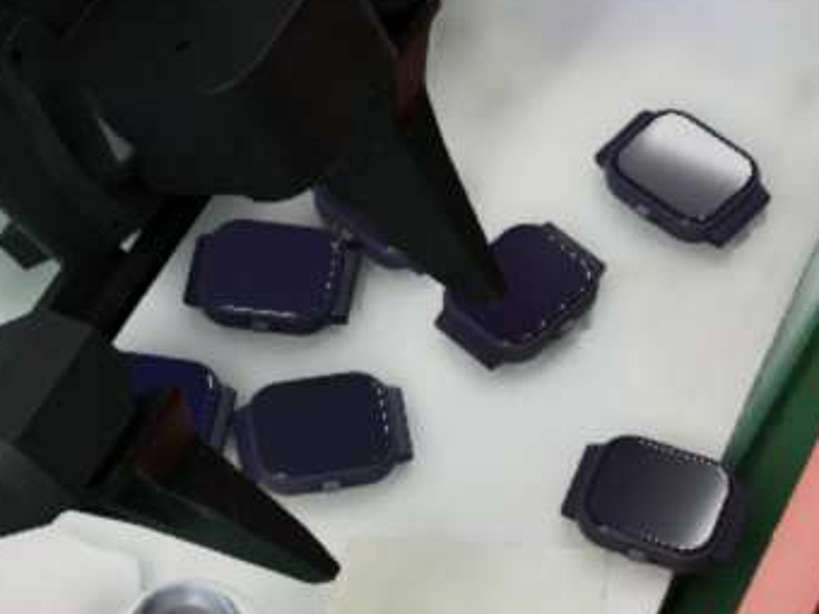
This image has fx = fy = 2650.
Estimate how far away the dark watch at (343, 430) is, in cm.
94.0
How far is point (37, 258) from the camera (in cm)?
61.3
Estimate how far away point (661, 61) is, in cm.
102.5
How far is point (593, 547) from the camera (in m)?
0.925
